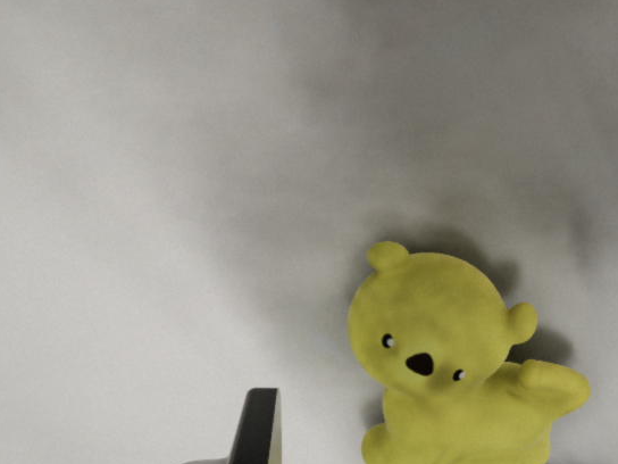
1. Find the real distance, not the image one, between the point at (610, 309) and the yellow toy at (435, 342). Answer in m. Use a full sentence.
From the point at (610, 309) to the yellow toy at (435, 342) it is 0.075 m.
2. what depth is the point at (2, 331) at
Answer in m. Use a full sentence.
The depth of the point at (2, 331) is 0.238 m.
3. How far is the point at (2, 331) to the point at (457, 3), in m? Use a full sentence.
The Euclidean distance from the point at (2, 331) to the point at (457, 3) measures 0.178 m.
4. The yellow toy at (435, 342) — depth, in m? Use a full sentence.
The yellow toy at (435, 342) lies at roughly 0.192 m from the camera.
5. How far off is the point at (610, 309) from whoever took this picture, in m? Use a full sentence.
From the lens, the point at (610, 309) is about 0.231 m away.
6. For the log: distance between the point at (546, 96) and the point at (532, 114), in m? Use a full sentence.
The vector from the point at (546, 96) to the point at (532, 114) has a length of 0.006 m.
